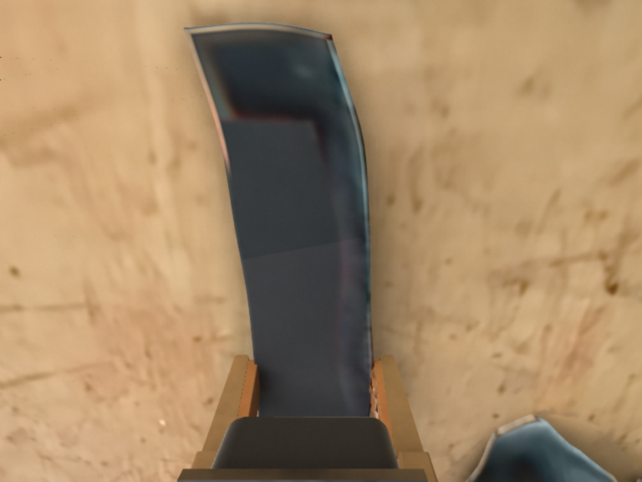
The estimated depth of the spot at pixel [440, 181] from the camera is 12 centimetres.
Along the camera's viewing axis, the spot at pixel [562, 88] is 11 centimetres out.
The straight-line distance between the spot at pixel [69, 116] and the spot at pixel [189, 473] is 10 centimetres.
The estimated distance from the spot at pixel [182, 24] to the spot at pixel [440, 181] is 8 centimetres.
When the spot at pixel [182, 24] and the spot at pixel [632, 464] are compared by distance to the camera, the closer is the spot at pixel [182, 24].
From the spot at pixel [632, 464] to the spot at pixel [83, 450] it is 22 centimetres.
